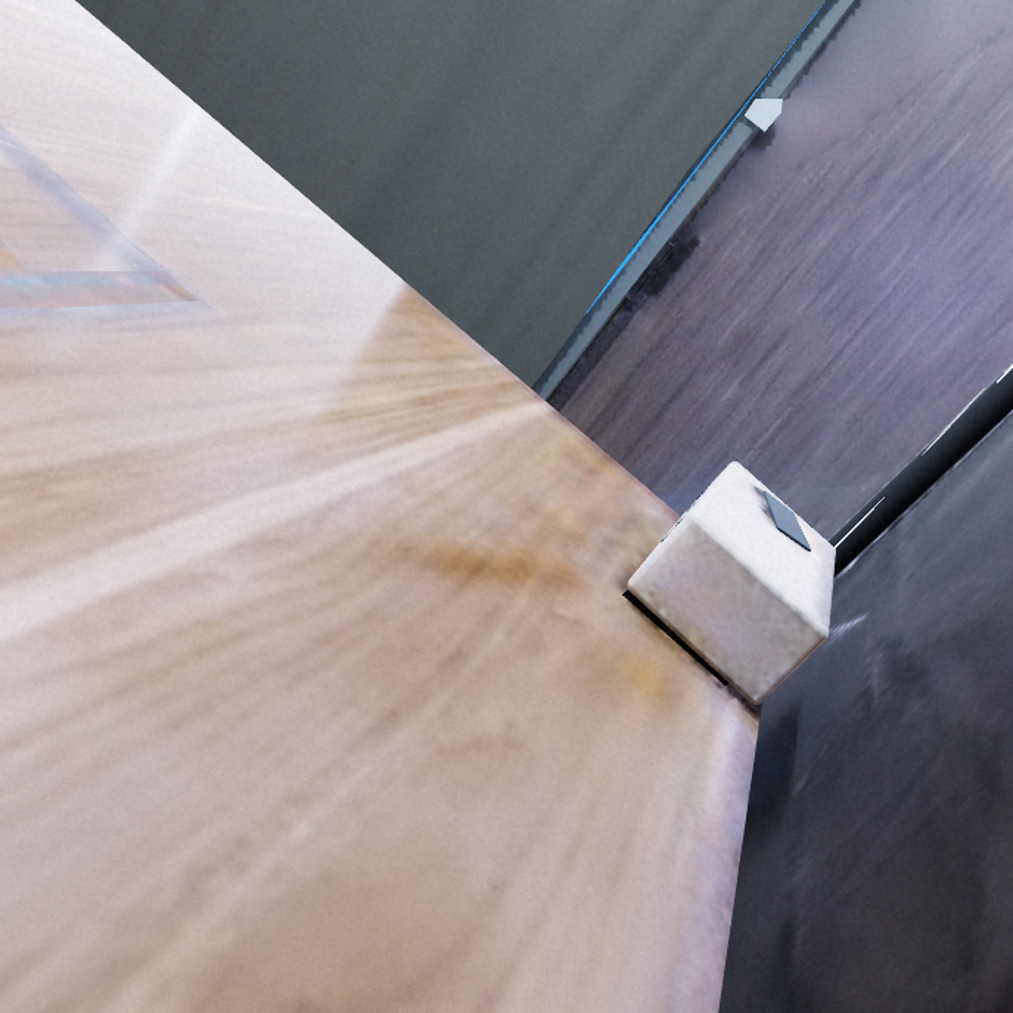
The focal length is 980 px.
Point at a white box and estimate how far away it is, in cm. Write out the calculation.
Pixel: (754, 587)
Edges: (675, 524), (816, 649)
Apparent size = √((816 - 675)² + (649 - 524)²) = 188 px
True size ≈ 7.3 cm
Depth = focal length · true size / apparent size = 980 · 7.3 / 188 = 38.1 cm
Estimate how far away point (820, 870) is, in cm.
32.4
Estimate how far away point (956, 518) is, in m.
0.536
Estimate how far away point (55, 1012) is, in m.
0.142
